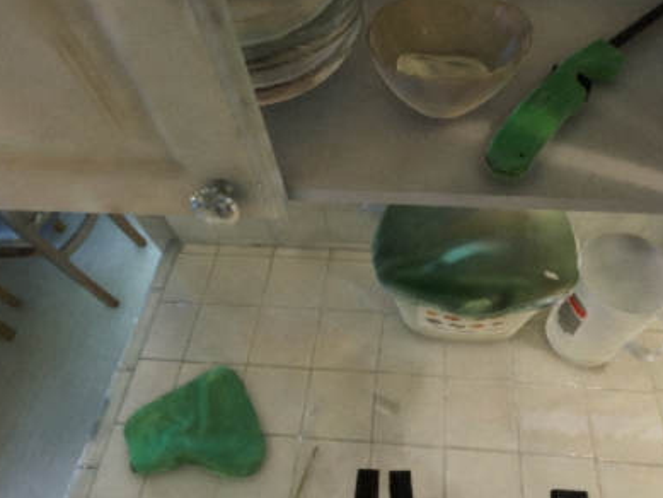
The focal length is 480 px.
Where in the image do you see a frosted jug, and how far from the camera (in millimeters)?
[604,324], 617 millimeters

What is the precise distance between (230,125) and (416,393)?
59.0 centimetres

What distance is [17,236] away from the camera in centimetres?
167.0

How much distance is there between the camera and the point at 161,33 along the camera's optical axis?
0.834ft

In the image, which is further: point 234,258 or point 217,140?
point 234,258

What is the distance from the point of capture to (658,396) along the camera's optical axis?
0.699m

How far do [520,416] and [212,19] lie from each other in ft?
2.285

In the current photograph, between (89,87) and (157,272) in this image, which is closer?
(89,87)

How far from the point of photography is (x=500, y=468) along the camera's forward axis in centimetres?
67.7

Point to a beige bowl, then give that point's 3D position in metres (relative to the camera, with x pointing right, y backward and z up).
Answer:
(415, 33), at (0.075, -0.414, 0.185)

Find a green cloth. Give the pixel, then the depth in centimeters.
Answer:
(224,437), 75.4 centimeters

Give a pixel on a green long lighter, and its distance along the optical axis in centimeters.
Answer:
(561,98), 36.2 centimeters

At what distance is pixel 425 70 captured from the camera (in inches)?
15.63

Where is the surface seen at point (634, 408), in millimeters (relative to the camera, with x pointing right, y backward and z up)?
(479, -694, -252)

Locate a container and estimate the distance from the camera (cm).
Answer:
[415, 301], 66.6 cm

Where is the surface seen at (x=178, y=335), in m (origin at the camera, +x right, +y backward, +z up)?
(-0.266, -0.880, -0.155)

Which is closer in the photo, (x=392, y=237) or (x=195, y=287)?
(x=392, y=237)

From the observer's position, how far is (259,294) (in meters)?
0.907

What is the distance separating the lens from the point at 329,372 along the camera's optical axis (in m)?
0.800

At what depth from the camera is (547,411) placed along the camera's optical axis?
71.1 cm

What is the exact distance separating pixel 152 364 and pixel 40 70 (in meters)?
0.657

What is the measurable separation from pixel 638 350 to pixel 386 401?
390 millimetres
